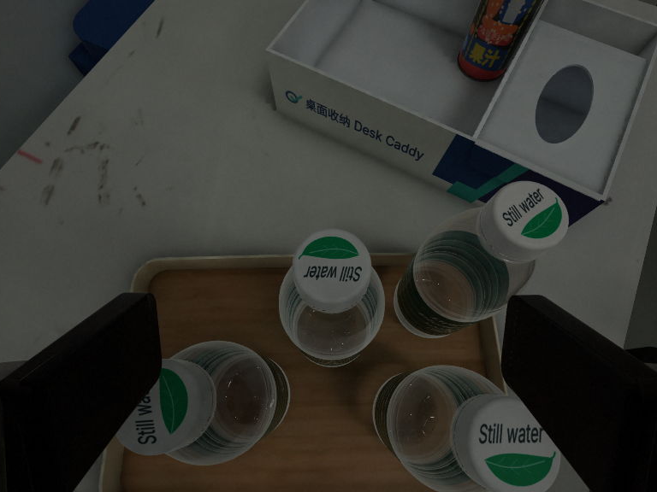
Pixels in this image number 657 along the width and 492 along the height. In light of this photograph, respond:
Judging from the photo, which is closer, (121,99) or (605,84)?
(605,84)

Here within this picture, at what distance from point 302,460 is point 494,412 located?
0.21 metres

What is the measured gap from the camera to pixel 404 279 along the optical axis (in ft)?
0.91

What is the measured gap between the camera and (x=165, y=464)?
0.964 ft

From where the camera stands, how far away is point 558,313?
0.08 m

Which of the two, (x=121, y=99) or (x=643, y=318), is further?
(x=643, y=318)

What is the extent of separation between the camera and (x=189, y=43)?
1.465ft

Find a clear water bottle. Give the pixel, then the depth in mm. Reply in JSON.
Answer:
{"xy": [444, 273], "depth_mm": 202}

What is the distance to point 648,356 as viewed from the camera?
72.7 cm

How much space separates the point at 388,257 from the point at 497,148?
0.12 meters

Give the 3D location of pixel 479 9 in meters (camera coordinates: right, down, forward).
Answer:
(0.143, -0.225, 0.367)

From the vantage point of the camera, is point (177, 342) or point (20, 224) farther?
point (20, 224)

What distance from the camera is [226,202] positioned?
1.232 ft

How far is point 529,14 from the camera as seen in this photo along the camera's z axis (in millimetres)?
347

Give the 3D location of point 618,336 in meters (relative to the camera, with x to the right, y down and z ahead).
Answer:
(0.246, 0.078, 0.330)

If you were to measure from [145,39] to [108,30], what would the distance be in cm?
10.9

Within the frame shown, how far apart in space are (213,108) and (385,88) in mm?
186

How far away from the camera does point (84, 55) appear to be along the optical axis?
0.55 metres
